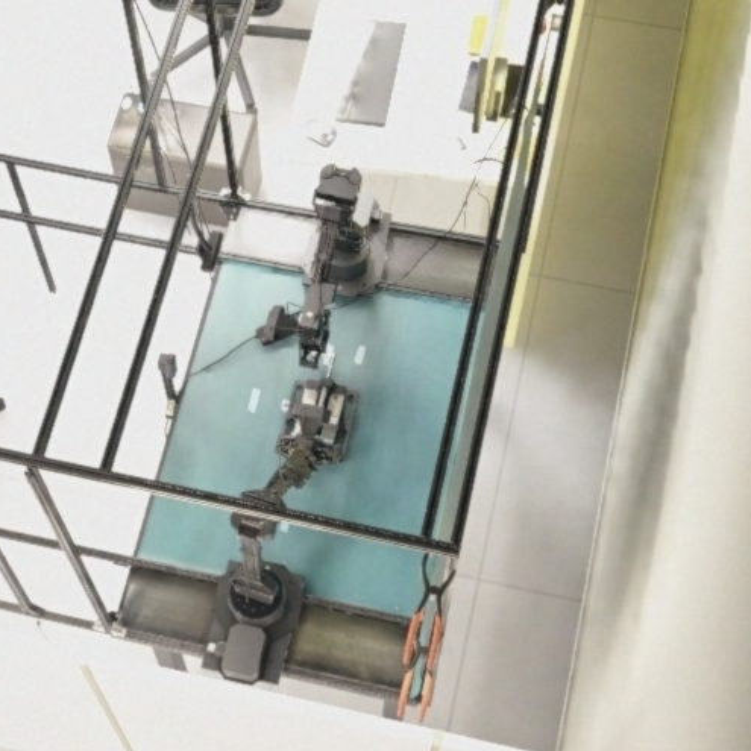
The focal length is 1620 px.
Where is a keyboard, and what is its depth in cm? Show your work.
Position in the image: (375, 58)
Endpoints: (350, 68), (395, 77)
Span in the image = √((395 - 350)² + (77 - 68)²) = 46 px
Real span ≈ 12.6 cm
Distance from the camera = focal length × real span / span in the image = 1620 × 12.6 / 46 = 443.7 cm
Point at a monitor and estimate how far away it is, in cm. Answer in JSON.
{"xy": [490, 88], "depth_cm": 418.8}
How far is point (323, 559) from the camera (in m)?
3.833
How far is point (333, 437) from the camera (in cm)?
392.4
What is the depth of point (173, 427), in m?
3.999
